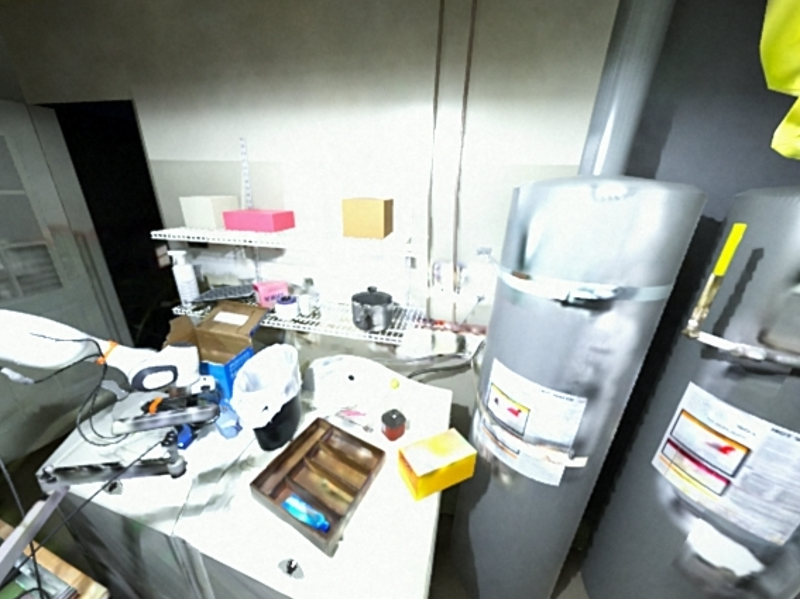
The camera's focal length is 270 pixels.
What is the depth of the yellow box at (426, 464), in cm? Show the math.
Physical size: about 24.4 cm
Opposite edges: (400, 477), (469, 445)
Size in pixels = sqrt((469 - 400)^2 + (477 - 445)^2) = 76 px
Distance from the camera = focal length * physical size / size in pixels = 270 * 24.4 / 76 = 86.7 cm
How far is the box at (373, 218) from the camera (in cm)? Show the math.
Physical size: about 22.5 cm
Opposite edges: (341, 218), (393, 218)
Size in pixels = 393 - 341 = 52 px
Distance from the camera = focal length * physical size / size in pixels = 270 * 22.5 / 52 = 116.8 cm
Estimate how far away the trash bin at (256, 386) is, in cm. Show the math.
Physical size: about 35.6 cm
Opposite edges: (263, 351), (268, 450)
Size in pixels = sqrt((268 - 263)^2 + (450 - 351)^2) = 99 px
Distance from the camera = focal length * physical size / size in pixels = 270 * 35.6 / 99 = 97.1 cm
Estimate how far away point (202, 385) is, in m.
0.950
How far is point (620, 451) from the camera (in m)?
1.403
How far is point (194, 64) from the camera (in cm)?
125.7
